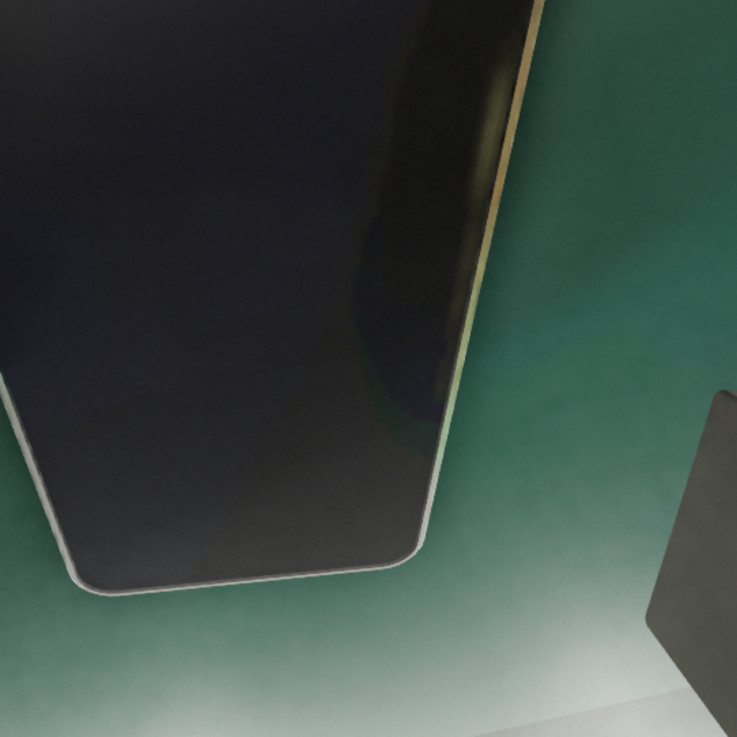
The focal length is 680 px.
<question>Where along the depth axis is the point at (491, 429), counting from the camera? Use a full sentence.</question>
<answer>Measured from the camera, the point at (491, 429) is 145 mm away.</answer>
<question>Which is closer to the camera if you compare the point at (370, 157) and the point at (464, 419)? Use a full sentence.</question>
<answer>Measured from the camera, the closer of the point at (370, 157) and the point at (464, 419) is the point at (370, 157).</answer>
<question>Along the viewing direction, how far away is the point at (86, 510)? Use a full sentence.</question>
<answer>The z-distance from the camera to the point at (86, 510) is 121 mm.</answer>
<question>If I'm looking through this camera, how far away is the point at (613, 514)? Use a full sentence.</question>
<answer>Looking through the camera, the point at (613, 514) is about 174 mm away.</answer>
<question>Is it more than 90 mm from the camera to the point at (210, 407)? (yes/no)</question>
<answer>yes</answer>
